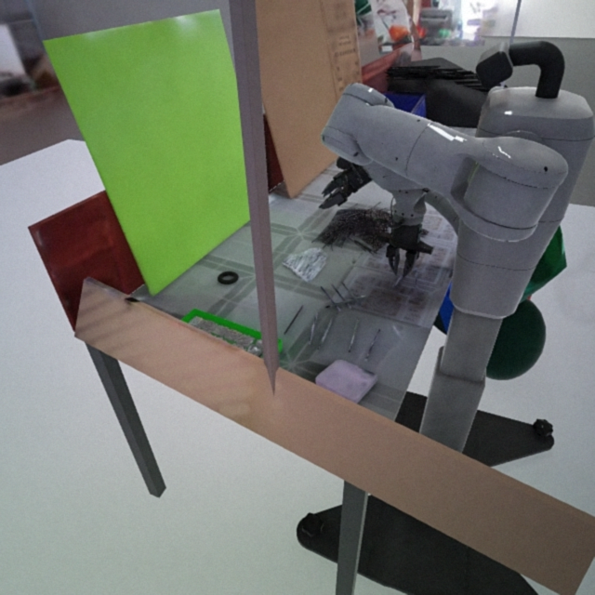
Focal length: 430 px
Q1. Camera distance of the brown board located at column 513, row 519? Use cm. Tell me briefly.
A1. Roughly 59.6 cm from the viewpoint.

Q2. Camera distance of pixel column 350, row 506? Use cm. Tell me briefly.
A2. Roughly 81.0 cm from the viewpoint.

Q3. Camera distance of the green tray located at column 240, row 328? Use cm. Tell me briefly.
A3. Roughly 102.2 cm from the viewpoint.

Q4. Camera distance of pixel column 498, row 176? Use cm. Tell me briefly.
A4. Roughly 58.3 cm from the viewpoint.

